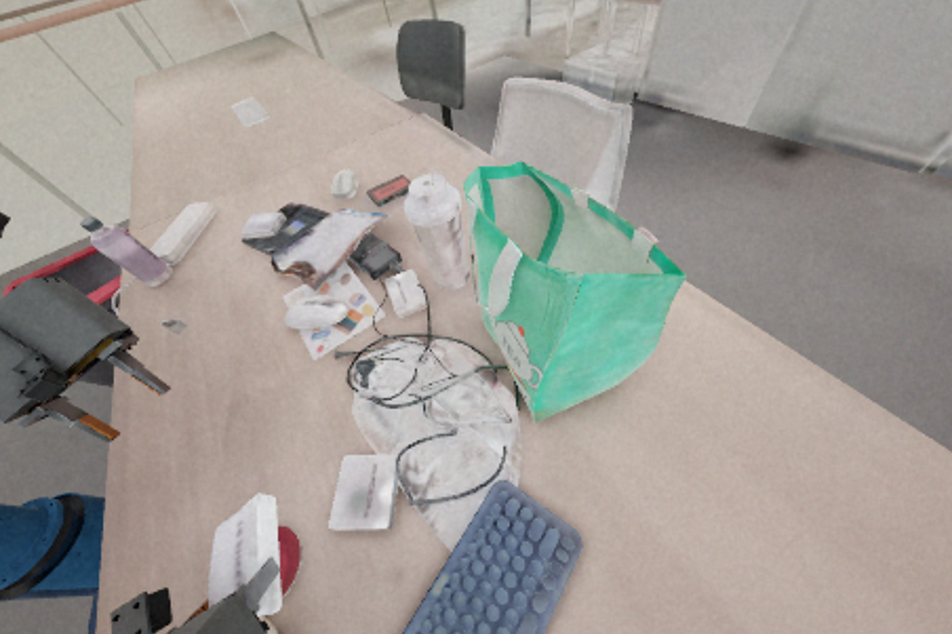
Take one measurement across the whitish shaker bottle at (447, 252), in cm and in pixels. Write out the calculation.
Physical size ≈ 7.3 cm
Endpoints: (425, 258), (465, 249)
Size in pixels = √((465 − 425)² + (258 − 249)²) = 41 px
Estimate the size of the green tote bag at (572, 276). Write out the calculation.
Physical size ≈ 32.1 cm
Endpoints: (514, 164), (625, 377)
Size in pixels = √((625 − 514)² + (377 − 164)²) = 240 px
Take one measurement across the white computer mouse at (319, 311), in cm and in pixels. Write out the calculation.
Physical size ≈ 11.7 cm
Endpoints: (286, 311), (347, 311)
Size in pixels = 347 − 286 = 61 px
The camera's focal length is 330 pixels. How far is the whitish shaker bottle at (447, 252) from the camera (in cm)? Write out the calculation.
Depth = focal length × physical size ÷ size in pixels = 330 × 7.3 ÷ 41 = 58.8 cm
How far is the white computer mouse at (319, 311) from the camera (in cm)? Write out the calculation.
Depth = focal length × physical size ÷ size in pixels = 330 × 11.7 ÷ 61 = 63.3 cm
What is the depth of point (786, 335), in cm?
127.6
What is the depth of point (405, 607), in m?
0.382
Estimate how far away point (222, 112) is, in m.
1.508
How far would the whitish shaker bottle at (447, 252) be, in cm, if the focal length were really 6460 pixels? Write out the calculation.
Depth = focal length × physical size ÷ size in pixels = 6460 × 7.3 ÷ 41 = 1150.2 cm
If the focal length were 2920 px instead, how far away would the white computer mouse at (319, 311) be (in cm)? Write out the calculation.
Depth = focal length × physical size ÷ size in pixels = 2920 × 11.7 ÷ 61 = 560.1 cm
